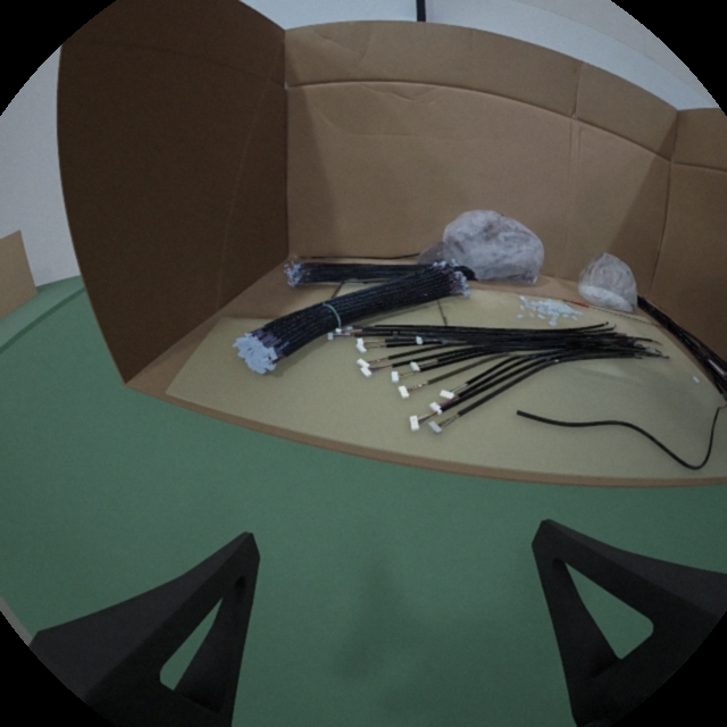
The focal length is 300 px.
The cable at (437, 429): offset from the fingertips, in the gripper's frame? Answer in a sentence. It's 2.0 inches to the right, 1.6 inches down and 6.5 inches forward.
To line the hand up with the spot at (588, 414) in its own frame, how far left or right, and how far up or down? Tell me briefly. You'd move 9.3 inches to the right and 1.7 inches down.
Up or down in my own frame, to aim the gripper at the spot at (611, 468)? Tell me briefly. Go down.
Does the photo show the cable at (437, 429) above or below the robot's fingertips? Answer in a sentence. In the photo, the cable at (437, 429) is above the robot's fingertips.
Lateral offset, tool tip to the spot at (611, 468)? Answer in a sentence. Taken left-right from the claw, the spot at (611, 468) is located 8.7 inches to the right.
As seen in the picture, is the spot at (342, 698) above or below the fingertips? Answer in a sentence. In the picture, the spot at (342, 698) is below the fingertips.
